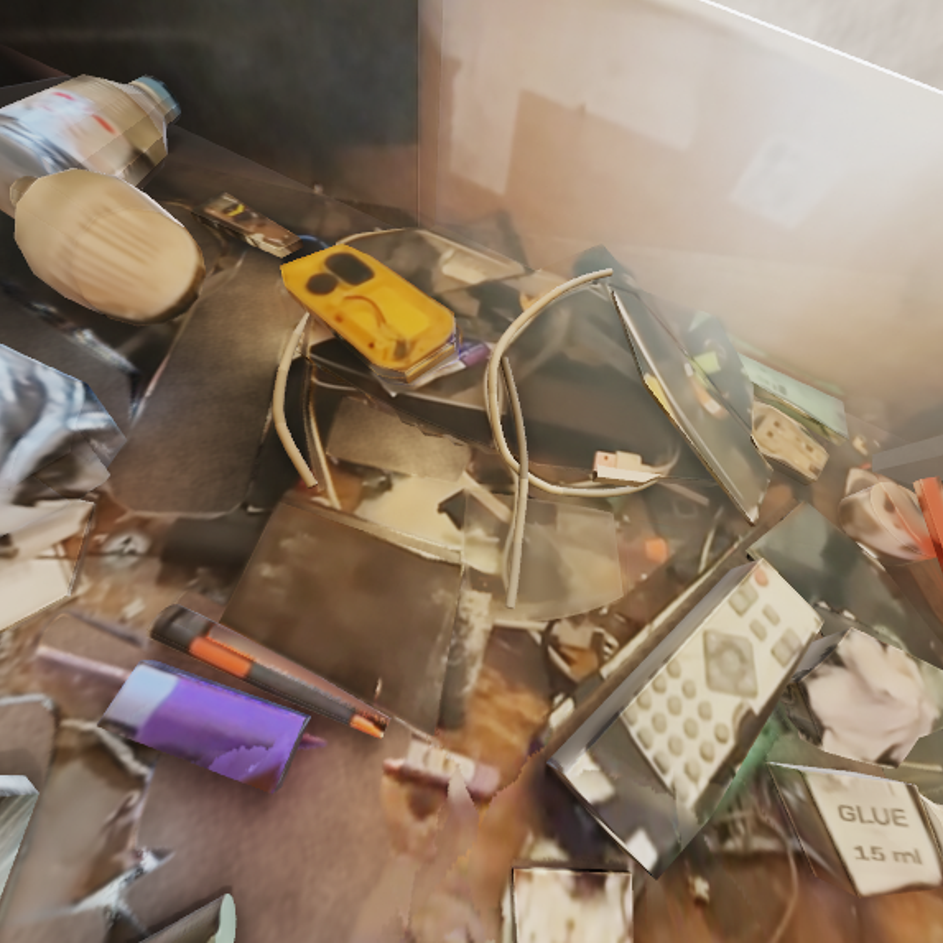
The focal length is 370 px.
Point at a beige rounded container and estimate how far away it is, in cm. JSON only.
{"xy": [81, 237], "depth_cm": 17.5}
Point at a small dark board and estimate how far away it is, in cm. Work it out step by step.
Pixel: (219, 218)
Edge pixels: (202, 202), (303, 246)
Span in the image = sqrt((303 - 202)**2 + (246 - 202)**2) = 110 px
Actual span ~ 8.4 cm
Distance from the camera = focal length * actual span / span in the image = 370 * 8.4 / 110 = 28.3 cm
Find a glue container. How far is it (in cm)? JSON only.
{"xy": [868, 812], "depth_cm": 14.9}
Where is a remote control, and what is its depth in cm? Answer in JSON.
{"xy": [662, 784], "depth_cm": 13.9}
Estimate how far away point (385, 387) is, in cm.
21.4
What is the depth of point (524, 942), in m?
0.127
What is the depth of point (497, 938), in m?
0.129
